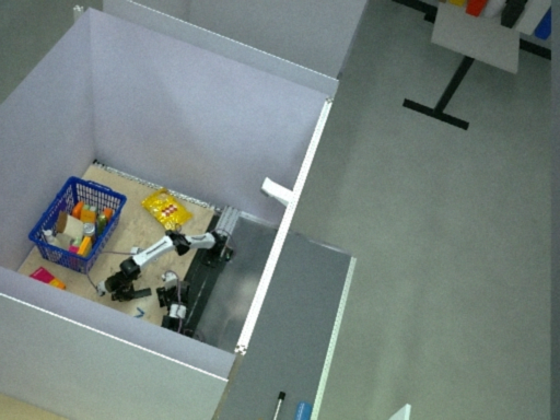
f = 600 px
Give me the depth of the blue shopping basket at pixel (74, 179).
A: 2.9 m
B: 4.1 m
=> A
how far away is the blue shopping basket at pixel (74, 179) from the yellow bag at pixel (173, 214)
A: 0.2 m
B: 0.5 m
=> B
The spot at (54, 358) vs the yellow bag at pixel (173, 214), which is nearer the lens?
A: the yellow bag at pixel (173, 214)
B: the spot at (54, 358)
=> B
How far away does the spot at (230, 59) sit from the point where this was shot?
A: 2.5 m
B: 5.2 m
=> A
The spot at (154, 398) to the spot at (59, 341), how far (meters)? Round it.
=> 0.4 m
Could you check if the spot at (81, 82) is closer to the camera than 2 m?
A: No
B: Yes
=> A
what depth is the spot at (154, 398) at
A: 1.9 m
B: 8.0 m
C: 3.9 m
=> A
